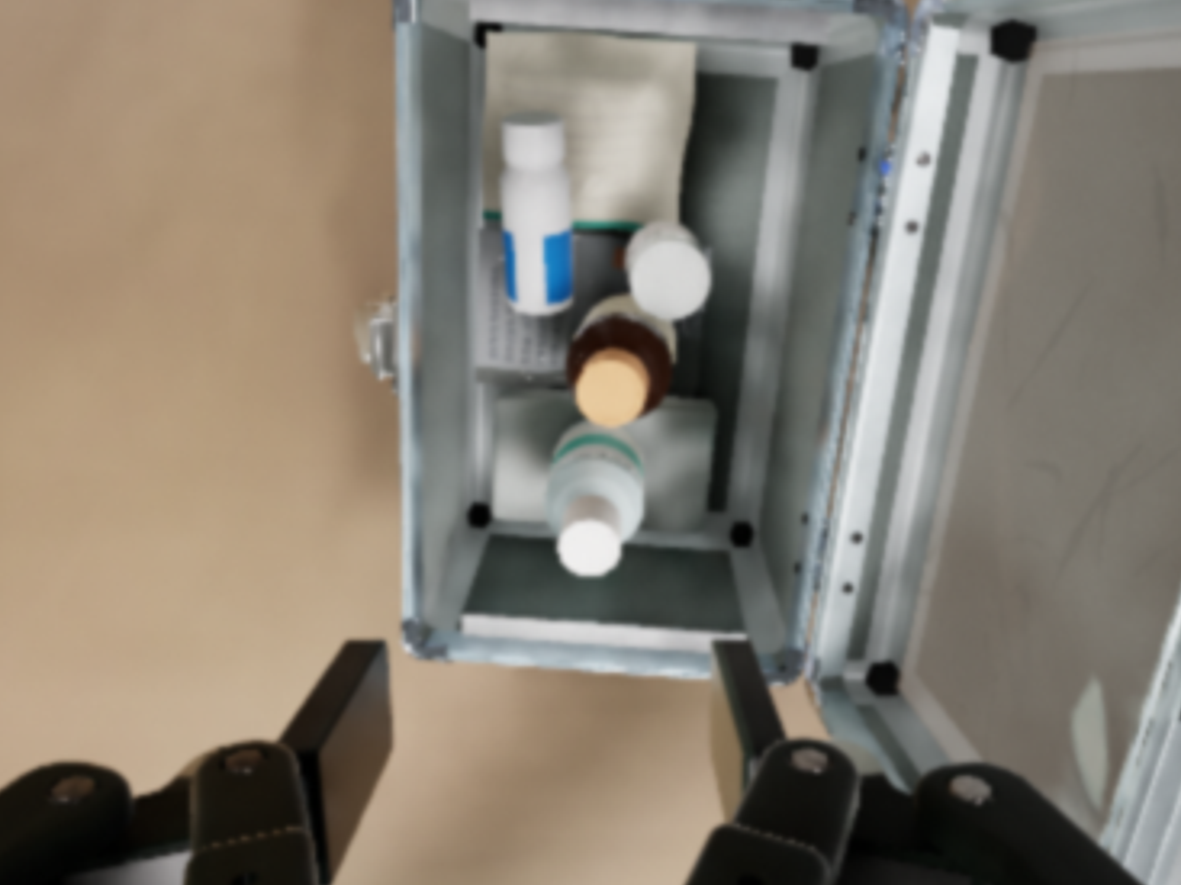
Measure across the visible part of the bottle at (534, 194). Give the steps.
True span ≈ 8.3 cm
Edge pixels: (530, 110), (542, 314)
Span in the image = √((542 − 530)² + (314 − 110)²) = 204 px
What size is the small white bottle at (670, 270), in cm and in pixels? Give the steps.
True span ≈ 3.2 cm
Edge pixels: (628, 270), (707, 270)
Span in the image = 707 − 628 = 79 px
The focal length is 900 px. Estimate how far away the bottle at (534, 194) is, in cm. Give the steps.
Distance from the camera = focal length × true span / span in the image = 900 × 8.3 / 204 = 36.6 cm
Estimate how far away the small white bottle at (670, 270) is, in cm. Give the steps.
Distance from the camera = focal length × true span / span in the image = 900 × 3.2 / 79 = 36.5 cm
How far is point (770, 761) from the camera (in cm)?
11.0
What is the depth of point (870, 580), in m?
0.340
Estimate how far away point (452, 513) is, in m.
0.423
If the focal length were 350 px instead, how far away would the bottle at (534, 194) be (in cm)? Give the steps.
Distance from the camera = focal length × true span / span in the image = 350 × 8.3 / 204 = 14.2 cm
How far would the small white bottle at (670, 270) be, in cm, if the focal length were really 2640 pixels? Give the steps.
Distance from the camera = focal length × true span / span in the image = 2640 × 3.2 / 79 = 106.9 cm
